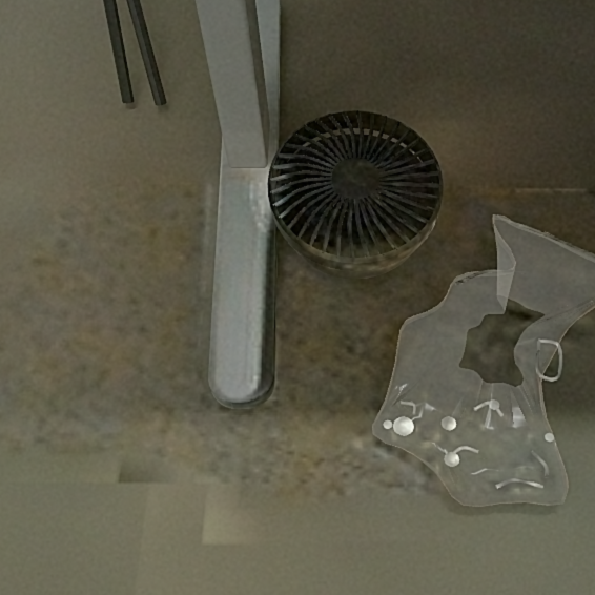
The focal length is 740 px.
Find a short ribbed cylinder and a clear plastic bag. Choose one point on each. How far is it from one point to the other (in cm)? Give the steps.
Short ribbed cylinder: pixel (350, 187), depth ~ 86.2 cm
Clear plastic bag: pixel (508, 425), depth ~ 77.2 cm
Gap in the image plane ~ 31.4 cm
Depth gap = 86.2 - 77.2 = 9.0 cm
Straight-line distance = sqrt(gap in the image plane**2 + depth gap**2) = sqrt(31.4**2 + 9.0**2) = 32.7 cm
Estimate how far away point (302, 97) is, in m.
1.043
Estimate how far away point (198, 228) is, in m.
0.937
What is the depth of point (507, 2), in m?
1.142
